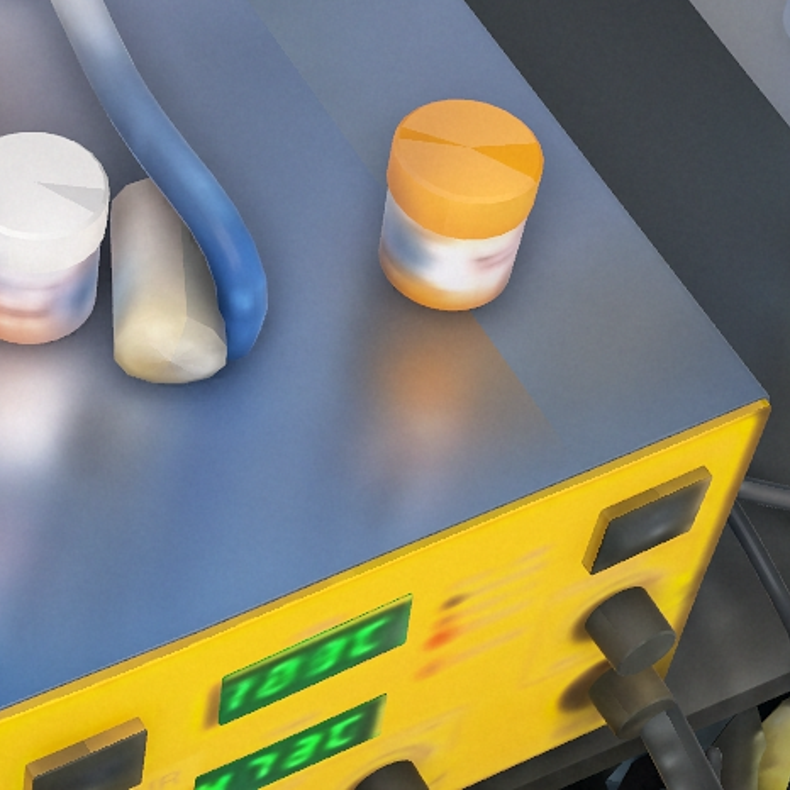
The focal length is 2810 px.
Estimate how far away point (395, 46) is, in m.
0.671
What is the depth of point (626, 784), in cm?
81.2
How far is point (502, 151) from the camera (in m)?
0.598
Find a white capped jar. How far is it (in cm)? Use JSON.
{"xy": [53, 307], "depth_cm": 59.4}
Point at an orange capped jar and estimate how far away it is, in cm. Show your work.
Pixel: (458, 272)
Edges: (379, 243), (511, 269)
Size in the image = sqrt((511 - 379)**2 + (269 - 243)**2) = 135 px
Physical size ~ 3.0 cm
Depth = focal length * physical size / size in the image = 2810 * 3.0 / 135 = 62.4 cm
